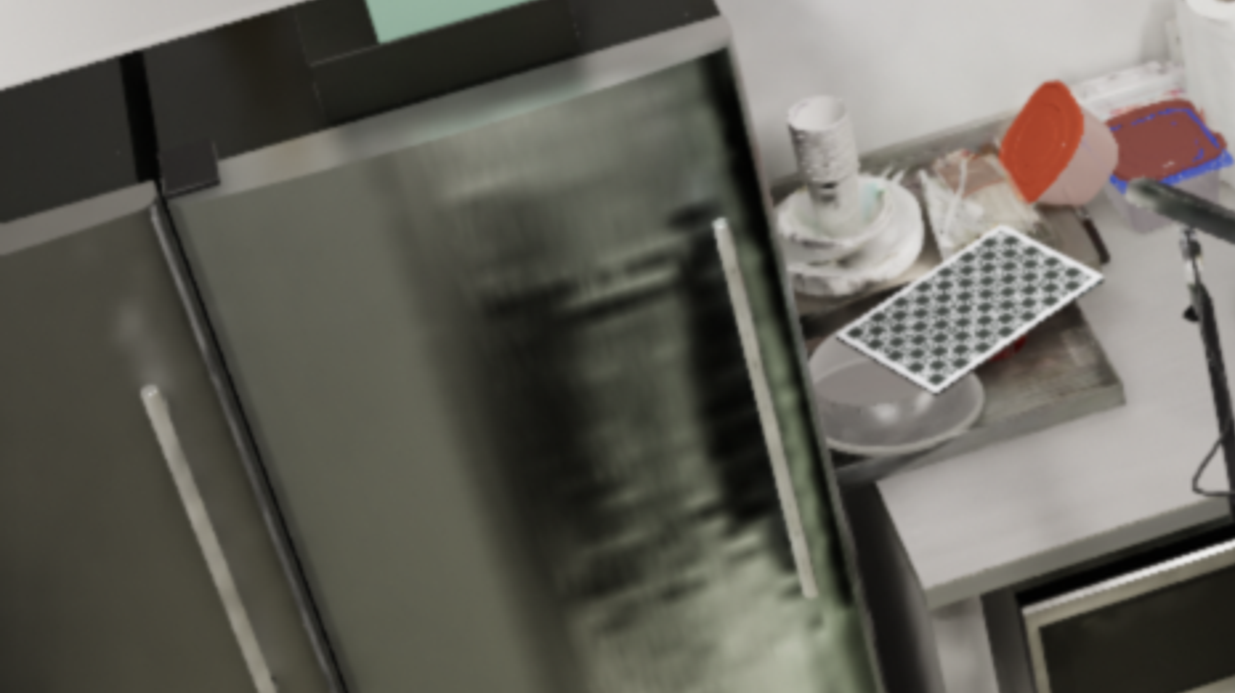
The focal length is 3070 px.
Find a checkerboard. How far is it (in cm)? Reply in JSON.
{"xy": [930, 335], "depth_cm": 396.8}
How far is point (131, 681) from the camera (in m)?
3.571
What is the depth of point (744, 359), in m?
3.538
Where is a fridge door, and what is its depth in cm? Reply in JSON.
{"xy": [503, 317], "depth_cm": 341.0}
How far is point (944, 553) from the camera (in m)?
3.786
